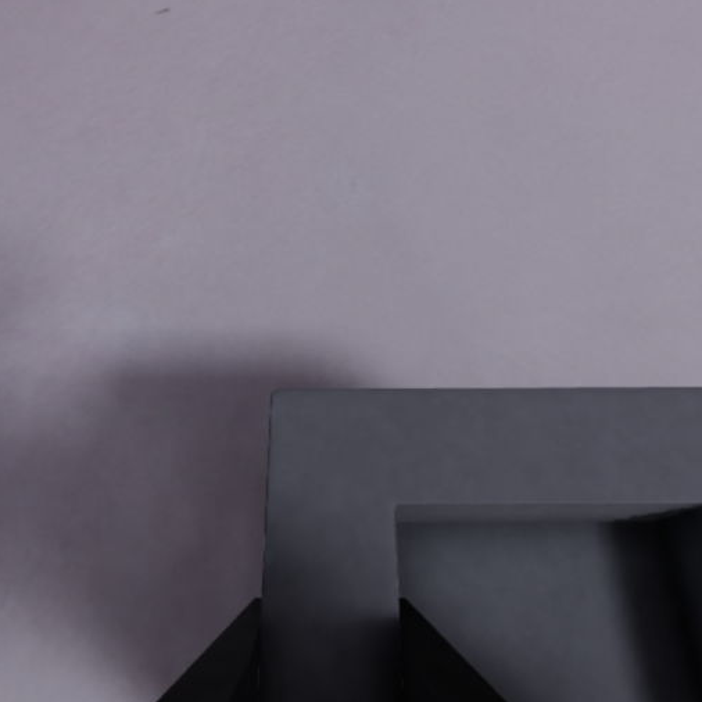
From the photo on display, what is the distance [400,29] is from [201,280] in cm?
19.2

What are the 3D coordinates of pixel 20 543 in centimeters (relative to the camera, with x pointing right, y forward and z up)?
(-11.5, 19.9, -6.6)

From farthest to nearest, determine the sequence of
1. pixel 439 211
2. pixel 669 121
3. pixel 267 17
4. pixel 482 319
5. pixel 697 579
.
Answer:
1. pixel 267 17
2. pixel 669 121
3. pixel 439 211
4. pixel 482 319
5. pixel 697 579

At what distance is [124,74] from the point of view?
0.302 metres

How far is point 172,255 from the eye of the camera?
0.252m

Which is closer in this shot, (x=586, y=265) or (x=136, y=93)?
(x=586, y=265)

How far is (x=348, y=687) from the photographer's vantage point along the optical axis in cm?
8.2

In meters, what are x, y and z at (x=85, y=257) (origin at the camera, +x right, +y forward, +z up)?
(-0.118, 0.251, 0.042)

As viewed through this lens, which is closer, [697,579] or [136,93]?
[697,579]

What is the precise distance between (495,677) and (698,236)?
0.236 m

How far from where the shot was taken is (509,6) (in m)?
0.333

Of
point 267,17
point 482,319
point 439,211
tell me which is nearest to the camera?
point 482,319

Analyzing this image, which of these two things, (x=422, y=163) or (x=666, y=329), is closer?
(x=666, y=329)

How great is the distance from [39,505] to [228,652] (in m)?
0.161

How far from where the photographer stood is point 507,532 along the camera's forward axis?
0.351 ft

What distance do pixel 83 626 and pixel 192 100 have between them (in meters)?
0.244

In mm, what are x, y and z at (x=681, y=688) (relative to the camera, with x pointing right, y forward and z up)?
(53, 97, -54)

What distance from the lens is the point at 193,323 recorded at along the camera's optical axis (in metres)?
0.238

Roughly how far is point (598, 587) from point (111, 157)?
27.2 cm

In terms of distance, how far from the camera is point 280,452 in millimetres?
96

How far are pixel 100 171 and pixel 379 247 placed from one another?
0.461 ft

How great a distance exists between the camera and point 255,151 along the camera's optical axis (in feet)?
0.918

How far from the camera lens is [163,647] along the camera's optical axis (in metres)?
0.187
